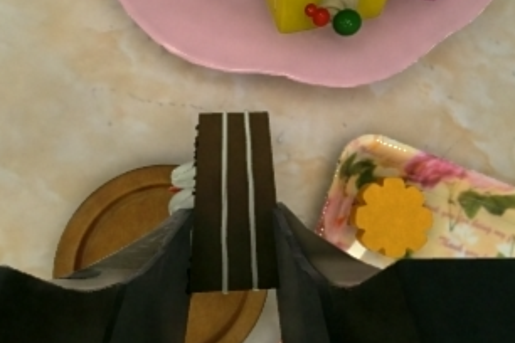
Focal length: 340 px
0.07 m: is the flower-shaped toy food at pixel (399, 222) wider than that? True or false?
false
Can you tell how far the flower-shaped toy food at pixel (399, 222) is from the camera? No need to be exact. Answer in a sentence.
It's 0.19 m away.
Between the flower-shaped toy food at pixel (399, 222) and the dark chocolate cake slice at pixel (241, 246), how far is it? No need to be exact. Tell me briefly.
Around 0.11 m.
